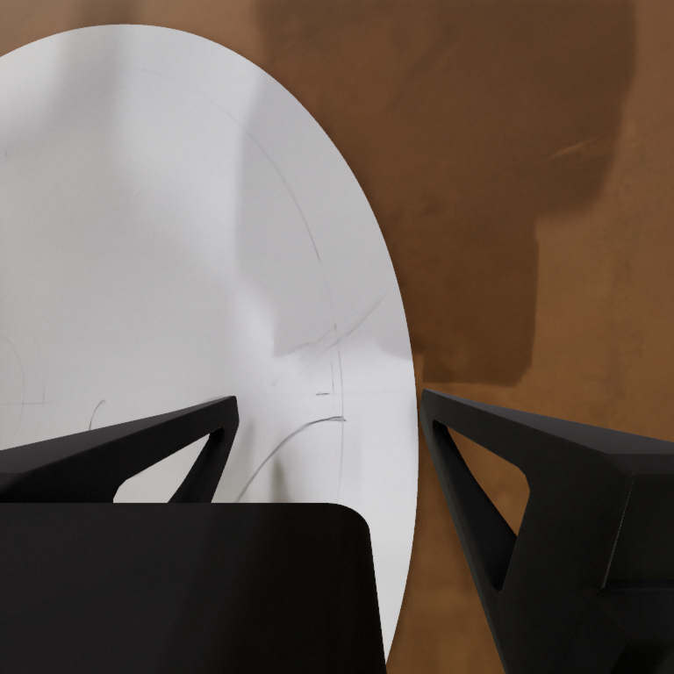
### How distant is the spot at pixel (437, 406) from the spot at pixel (670, 414)?
Options: 10 centimeters | 21 centimeters
10 centimeters

### Which one is less deep in the scene, the spot at pixel (437, 406) or the spot at pixel (569, 76)?
Options: the spot at pixel (569, 76) | the spot at pixel (437, 406)
the spot at pixel (437, 406)

### Which object, the spot at pixel (422, 369) or the spot at pixel (210, 459), has more distance to the camera?
Options: the spot at pixel (210, 459) | the spot at pixel (422, 369)
the spot at pixel (422, 369)

### From this vantage point, how far off is the spot at pixel (637, 32)?
Options: 13 centimeters | 7 centimeters
13 centimeters

### Is the separation between the spot at pixel (613, 111) and the camera under 30 centimeters?
Options: No | Yes
Yes

### distance camera the spot at pixel (670, 414)
Options: 51 centimeters | 24 centimeters | 111 centimeters | 11 centimeters
11 centimeters

